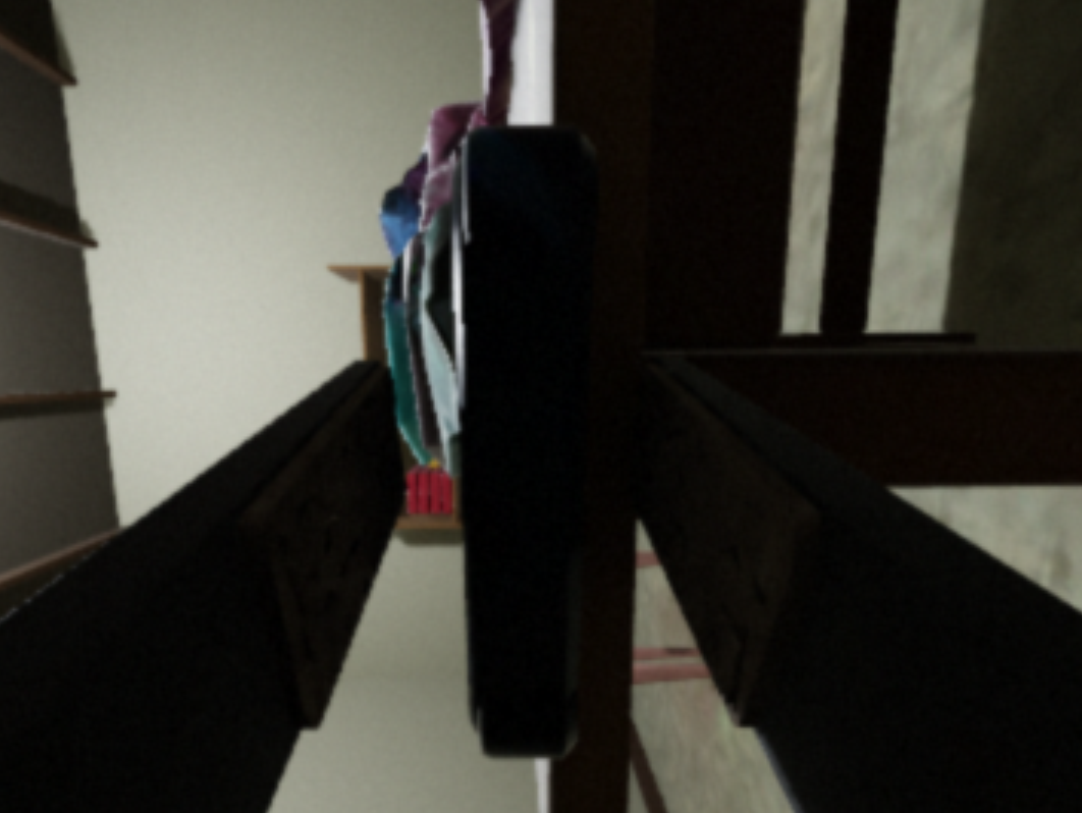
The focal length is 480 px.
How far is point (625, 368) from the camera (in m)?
0.10
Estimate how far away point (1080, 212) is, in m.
0.67
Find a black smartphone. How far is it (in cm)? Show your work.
Position in the image: (542, 353)
Edge pixels: (525, 125), (525, 757)
Apparent size = 757 - 125 = 632 px
Actual size ≈ 7.5 cm
Distance = focal length · actual size / apparent size = 480 · 7.5 / 632 = 5.7 cm
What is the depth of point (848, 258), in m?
0.81
